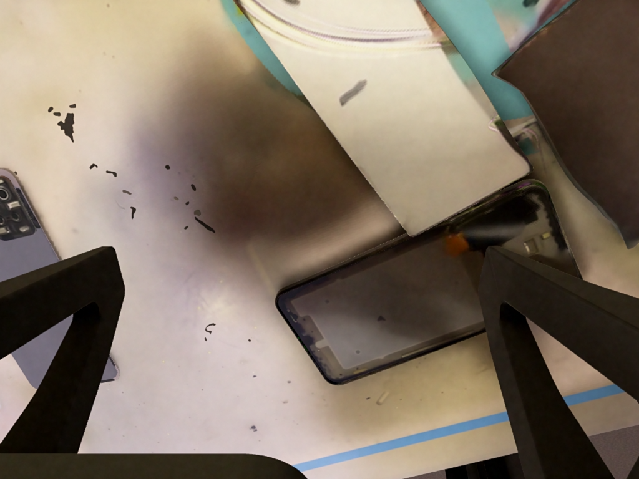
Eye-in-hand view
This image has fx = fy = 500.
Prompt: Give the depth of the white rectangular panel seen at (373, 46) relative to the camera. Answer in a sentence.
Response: Seen from the camera, the white rectangular panel seen at (373, 46) lies at a depth of 24.1 cm.

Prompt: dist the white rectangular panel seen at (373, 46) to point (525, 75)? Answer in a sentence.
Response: The straight-line distance between the white rectangular panel seen at (373, 46) and point (525, 75) is 7.3 cm.

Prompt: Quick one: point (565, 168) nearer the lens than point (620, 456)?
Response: Yes.

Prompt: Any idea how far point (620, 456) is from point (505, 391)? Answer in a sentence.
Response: Measured point to point, point (620, 456) and point (505, 391) are 145.7 cm apart.

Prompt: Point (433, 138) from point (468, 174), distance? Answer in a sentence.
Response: The distance from point (433, 138) to point (468, 174) is 2.7 cm.

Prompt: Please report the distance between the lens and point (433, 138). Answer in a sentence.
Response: Looking through the camera, point (433, 138) is about 25.4 cm away.

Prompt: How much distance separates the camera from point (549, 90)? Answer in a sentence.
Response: The z-distance from the camera to point (549, 90) is 23.8 cm.

